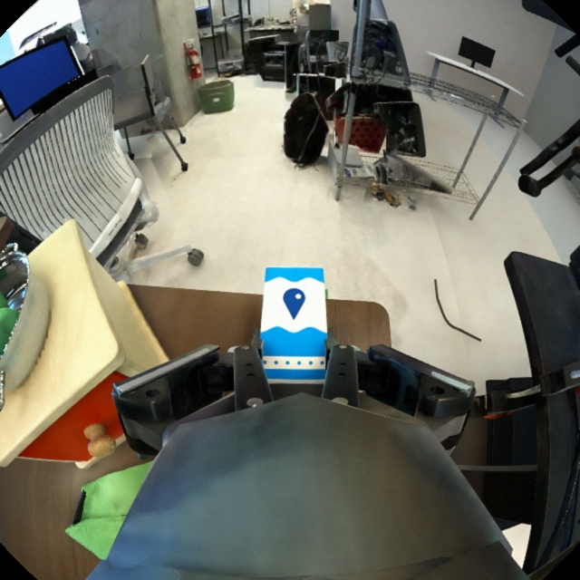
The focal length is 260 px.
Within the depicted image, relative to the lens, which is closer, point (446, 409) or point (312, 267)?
point (446, 409)

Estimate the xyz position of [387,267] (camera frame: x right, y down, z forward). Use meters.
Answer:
(0.446, -0.102, 1.156)

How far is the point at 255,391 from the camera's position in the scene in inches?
3.11

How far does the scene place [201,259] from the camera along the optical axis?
1.134 metres

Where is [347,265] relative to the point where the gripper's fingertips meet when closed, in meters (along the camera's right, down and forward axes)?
(0.254, -0.146, 0.984)

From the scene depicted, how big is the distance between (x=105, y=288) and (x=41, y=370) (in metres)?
0.094

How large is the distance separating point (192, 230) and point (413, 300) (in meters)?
1.108

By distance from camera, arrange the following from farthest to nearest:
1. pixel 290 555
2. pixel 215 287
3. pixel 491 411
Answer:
1. pixel 215 287
2. pixel 491 411
3. pixel 290 555

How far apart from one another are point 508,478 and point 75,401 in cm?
46.6

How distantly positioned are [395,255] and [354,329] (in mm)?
1077

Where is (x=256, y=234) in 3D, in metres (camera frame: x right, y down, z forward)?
(-0.159, -0.268, 1.246)

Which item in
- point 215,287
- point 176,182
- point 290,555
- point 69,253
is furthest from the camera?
point 176,182

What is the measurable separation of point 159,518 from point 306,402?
0.027 metres

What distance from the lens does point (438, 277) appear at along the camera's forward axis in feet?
3.722

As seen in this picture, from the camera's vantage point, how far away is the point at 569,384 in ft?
0.352

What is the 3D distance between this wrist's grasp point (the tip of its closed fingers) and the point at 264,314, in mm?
33

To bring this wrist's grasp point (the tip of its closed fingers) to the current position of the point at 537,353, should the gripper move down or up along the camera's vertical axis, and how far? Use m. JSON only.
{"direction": "down", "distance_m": 0.025}

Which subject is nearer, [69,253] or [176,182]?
[69,253]

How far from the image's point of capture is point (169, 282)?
1.101 metres

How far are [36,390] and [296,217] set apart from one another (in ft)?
4.269

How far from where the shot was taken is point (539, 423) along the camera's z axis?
142 millimetres

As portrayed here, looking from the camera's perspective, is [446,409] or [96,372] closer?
[446,409]

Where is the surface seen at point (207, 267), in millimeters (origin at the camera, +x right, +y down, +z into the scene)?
(-371, -99, 1142)

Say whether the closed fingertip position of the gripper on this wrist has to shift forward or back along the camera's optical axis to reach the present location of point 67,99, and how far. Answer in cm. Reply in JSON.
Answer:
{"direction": "forward", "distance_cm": 13.3}

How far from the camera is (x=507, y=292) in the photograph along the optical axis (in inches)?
43.26

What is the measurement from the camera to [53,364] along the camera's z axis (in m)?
0.106

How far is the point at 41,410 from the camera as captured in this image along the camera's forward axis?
3.58 inches
